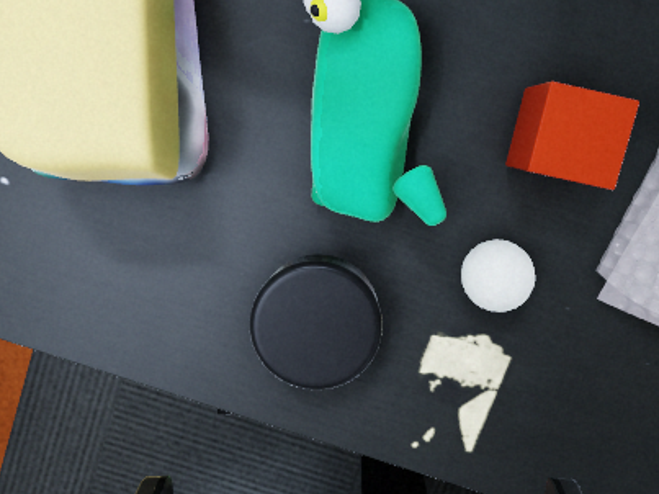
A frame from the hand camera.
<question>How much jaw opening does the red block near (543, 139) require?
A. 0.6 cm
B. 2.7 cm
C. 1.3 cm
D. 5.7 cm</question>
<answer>D</answer>
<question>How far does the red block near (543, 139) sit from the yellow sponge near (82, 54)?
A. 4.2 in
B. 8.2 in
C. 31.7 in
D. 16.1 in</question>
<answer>B</answer>
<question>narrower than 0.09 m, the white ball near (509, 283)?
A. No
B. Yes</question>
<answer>B</answer>
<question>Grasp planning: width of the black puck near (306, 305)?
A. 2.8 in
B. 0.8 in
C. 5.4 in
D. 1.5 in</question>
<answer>A</answer>
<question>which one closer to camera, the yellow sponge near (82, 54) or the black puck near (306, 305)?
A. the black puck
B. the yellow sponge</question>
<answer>B</answer>
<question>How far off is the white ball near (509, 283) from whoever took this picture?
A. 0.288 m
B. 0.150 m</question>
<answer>A</answer>
